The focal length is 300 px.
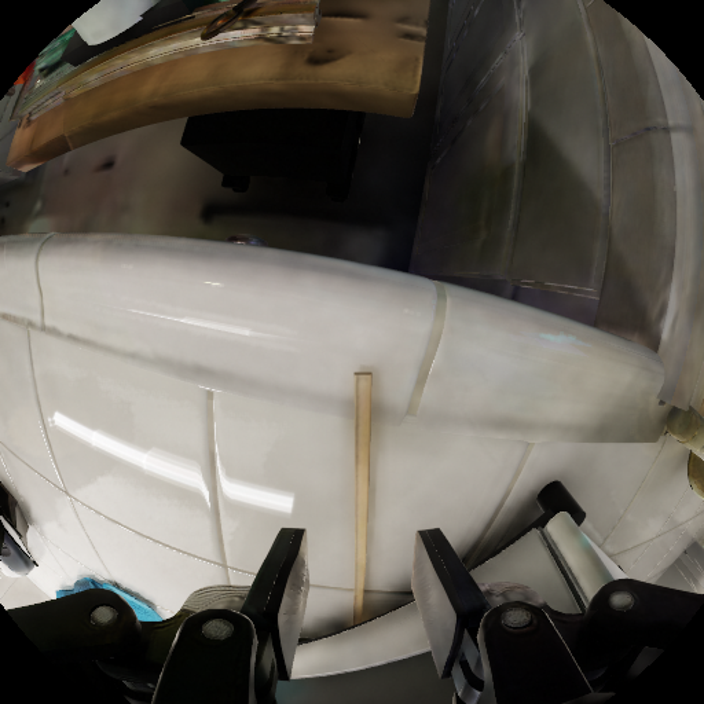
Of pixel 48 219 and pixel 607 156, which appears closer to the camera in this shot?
pixel 607 156

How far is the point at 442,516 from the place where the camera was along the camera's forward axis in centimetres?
9.8

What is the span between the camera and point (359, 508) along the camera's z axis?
9.2cm

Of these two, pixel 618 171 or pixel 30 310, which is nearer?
pixel 30 310

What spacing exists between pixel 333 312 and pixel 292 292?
1.2 cm

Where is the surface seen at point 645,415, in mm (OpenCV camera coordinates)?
(136, 30, 88)

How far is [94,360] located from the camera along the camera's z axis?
0.083 meters

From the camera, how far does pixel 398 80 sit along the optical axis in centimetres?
17.2

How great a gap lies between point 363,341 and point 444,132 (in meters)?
0.789

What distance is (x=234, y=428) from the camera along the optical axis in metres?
0.088

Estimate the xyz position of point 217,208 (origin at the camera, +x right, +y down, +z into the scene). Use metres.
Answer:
(-0.481, -0.516, 0.909)

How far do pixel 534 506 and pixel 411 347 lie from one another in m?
0.093

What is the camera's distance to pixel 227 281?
0.239 feet

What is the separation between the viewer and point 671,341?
0.254ft

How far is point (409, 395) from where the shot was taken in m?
0.084

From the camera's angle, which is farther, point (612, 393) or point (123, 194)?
point (123, 194)

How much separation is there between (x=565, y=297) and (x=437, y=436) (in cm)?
20.4
